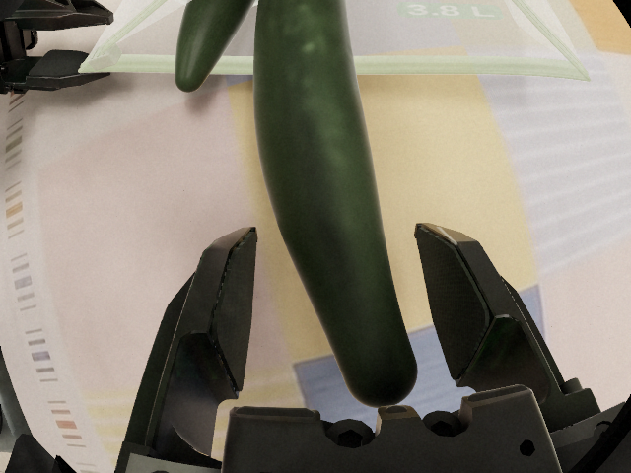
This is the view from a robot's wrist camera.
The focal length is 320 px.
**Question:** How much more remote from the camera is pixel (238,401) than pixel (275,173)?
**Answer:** My estimate is 0.059 m.

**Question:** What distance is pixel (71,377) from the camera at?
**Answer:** 0.148 m or so.

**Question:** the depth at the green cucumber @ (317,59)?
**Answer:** Somewhere near 0.094 m.

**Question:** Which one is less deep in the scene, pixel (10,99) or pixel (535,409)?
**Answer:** Pretty sure it's pixel (535,409).

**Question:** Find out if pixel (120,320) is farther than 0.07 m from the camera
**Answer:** Yes.

